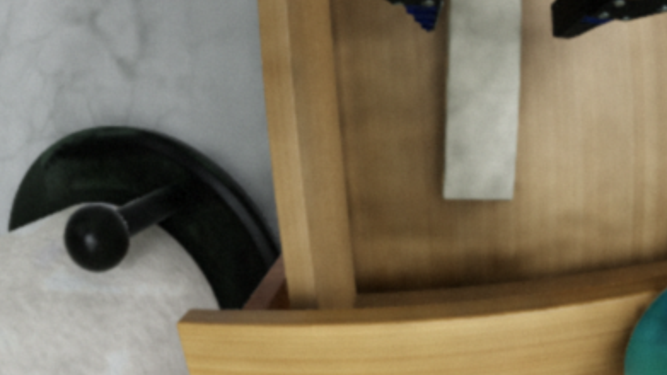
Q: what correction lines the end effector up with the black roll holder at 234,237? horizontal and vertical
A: Left by 122 mm; down by 92 mm
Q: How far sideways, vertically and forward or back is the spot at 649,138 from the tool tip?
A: Right by 81 mm; down by 43 mm; forward by 31 mm
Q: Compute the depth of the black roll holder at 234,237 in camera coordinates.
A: 248 mm
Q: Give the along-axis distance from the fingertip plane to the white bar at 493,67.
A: 16 mm
